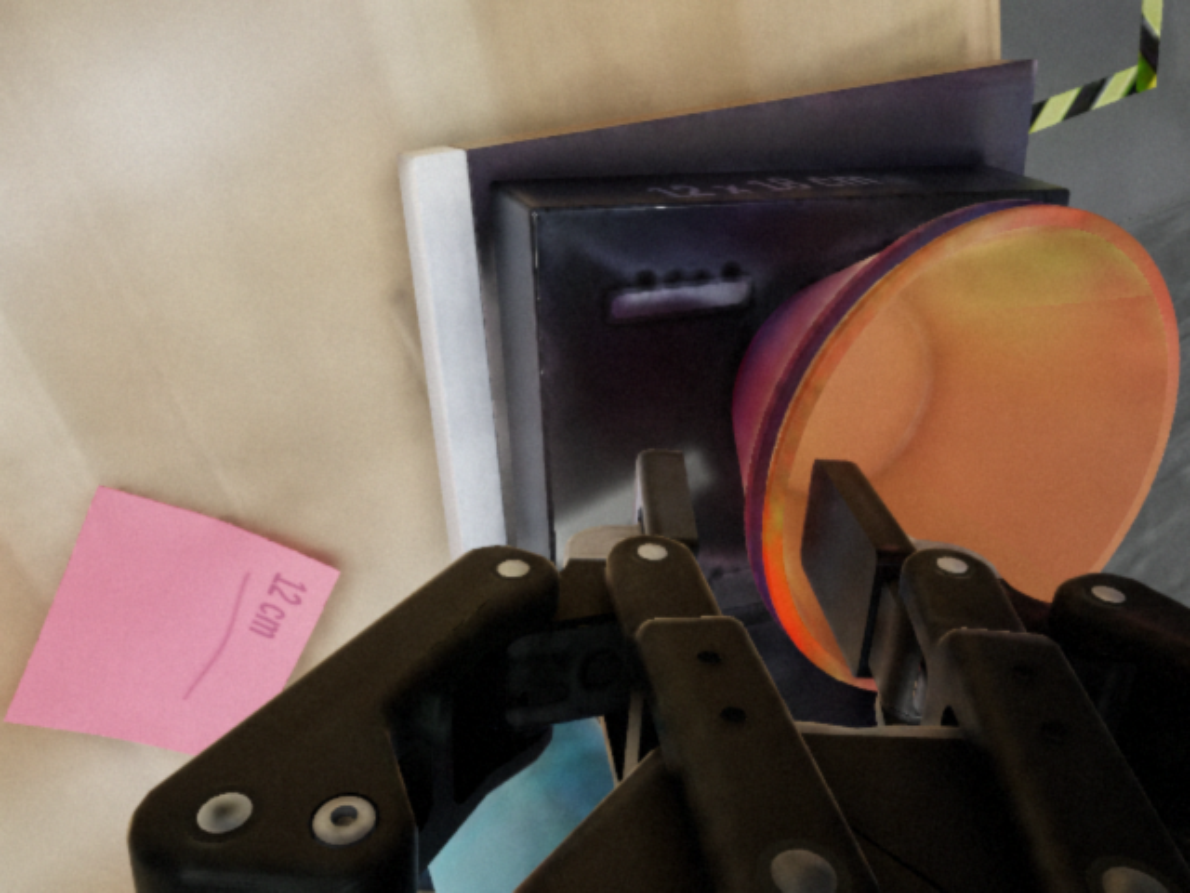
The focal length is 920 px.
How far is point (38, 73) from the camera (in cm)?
20.7
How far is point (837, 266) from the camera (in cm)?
25.0
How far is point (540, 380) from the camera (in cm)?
23.1
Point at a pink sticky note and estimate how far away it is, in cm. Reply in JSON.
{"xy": [127, 637], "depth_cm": 25.9}
